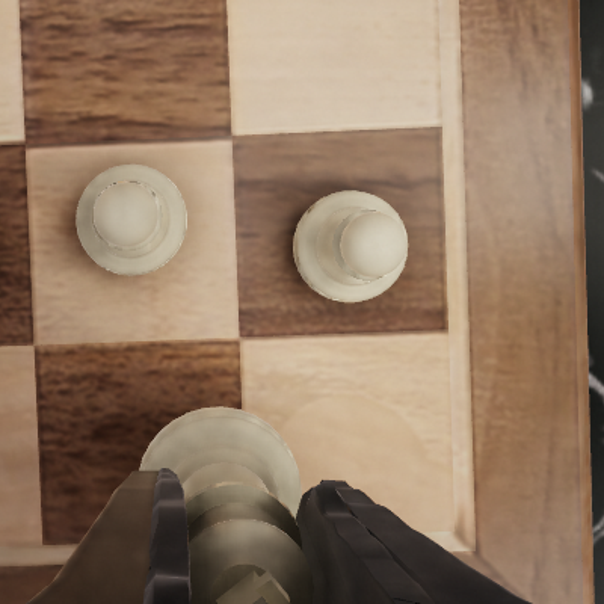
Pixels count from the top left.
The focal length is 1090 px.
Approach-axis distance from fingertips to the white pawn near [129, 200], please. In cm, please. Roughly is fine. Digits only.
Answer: 4
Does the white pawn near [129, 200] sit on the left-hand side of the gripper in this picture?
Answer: yep
